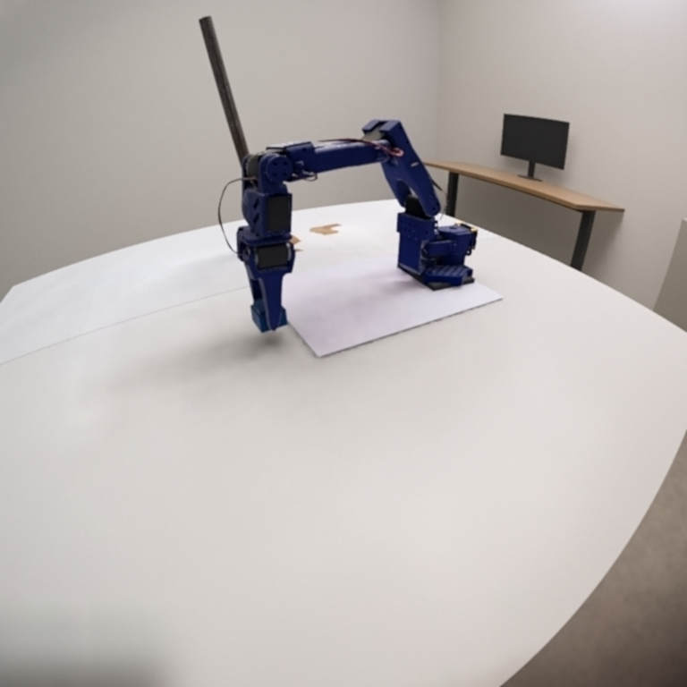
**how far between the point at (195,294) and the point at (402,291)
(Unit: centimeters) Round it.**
30 cm

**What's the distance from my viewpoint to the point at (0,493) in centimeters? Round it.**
19 cm

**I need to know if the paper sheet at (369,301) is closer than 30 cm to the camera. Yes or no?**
no

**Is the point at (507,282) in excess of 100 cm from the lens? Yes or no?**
no

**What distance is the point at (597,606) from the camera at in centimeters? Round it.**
61 cm

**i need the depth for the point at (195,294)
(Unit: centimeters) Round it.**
49 cm

